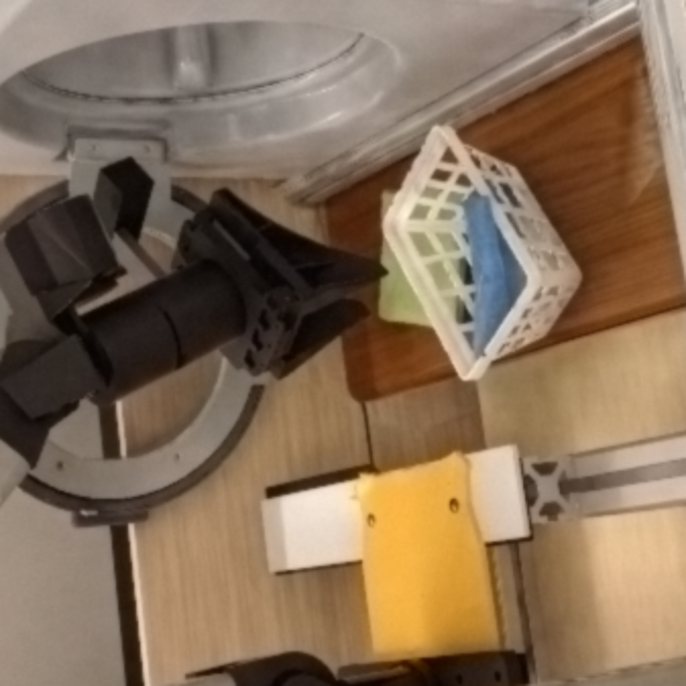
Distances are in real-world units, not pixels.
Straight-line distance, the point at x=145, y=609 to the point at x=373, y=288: 301mm.
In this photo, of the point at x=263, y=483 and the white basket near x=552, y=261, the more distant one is the point at x=263, y=483.
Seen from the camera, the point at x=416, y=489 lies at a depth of 1041mm.
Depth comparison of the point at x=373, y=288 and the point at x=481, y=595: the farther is the point at x=373, y=288.
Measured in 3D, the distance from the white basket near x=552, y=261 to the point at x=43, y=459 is 378mm.
